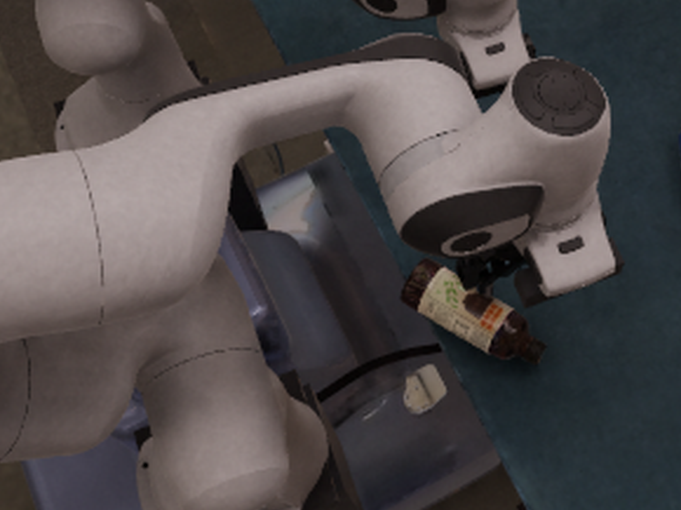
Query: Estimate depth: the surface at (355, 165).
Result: roughly 141.1 centimetres
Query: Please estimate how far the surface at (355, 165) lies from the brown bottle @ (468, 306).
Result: roughly 29.0 centimetres
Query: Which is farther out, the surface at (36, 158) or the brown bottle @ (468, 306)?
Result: the brown bottle @ (468, 306)
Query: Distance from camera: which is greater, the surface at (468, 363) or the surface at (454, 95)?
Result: the surface at (468, 363)
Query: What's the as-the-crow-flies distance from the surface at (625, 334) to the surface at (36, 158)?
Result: roughly 86.5 centimetres
